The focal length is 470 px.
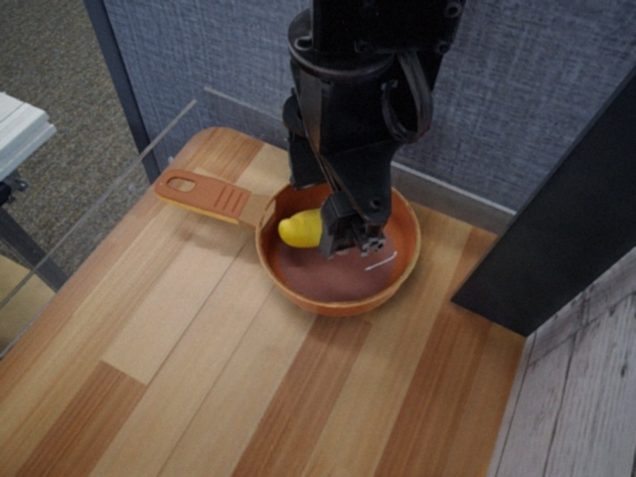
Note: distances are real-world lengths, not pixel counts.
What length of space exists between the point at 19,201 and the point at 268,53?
84.2 centimetres

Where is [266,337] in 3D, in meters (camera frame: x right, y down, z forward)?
(-0.028, 0.053, 0.256)

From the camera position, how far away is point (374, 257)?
0.922 ft

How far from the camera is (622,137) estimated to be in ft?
0.475

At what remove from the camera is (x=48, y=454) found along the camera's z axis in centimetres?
22.4

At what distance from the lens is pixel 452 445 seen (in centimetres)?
23.0

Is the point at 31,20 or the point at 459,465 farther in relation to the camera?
the point at 31,20

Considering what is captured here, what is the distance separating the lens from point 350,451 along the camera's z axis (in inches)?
8.95

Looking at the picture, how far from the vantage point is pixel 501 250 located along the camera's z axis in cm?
21.3

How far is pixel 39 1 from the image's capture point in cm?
128.3

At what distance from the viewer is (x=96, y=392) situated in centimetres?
24.0

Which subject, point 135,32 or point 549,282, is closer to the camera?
point 549,282

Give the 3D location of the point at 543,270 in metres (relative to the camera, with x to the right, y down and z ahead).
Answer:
(0.099, 0.014, 0.209)

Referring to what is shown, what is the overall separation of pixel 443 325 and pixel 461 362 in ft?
0.071

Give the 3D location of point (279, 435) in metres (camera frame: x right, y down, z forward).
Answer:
(-0.019, 0.096, 0.230)

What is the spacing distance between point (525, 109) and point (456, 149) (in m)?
0.051

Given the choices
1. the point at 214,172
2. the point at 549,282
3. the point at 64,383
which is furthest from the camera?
the point at 214,172

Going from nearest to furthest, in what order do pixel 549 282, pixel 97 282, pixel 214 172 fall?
pixel 549 282, pixel 97 282, pixel 214 172

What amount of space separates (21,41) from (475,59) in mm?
1317

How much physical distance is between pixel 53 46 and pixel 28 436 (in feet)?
4.054

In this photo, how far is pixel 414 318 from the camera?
0.865 ft

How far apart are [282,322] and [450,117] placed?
6.23 inches
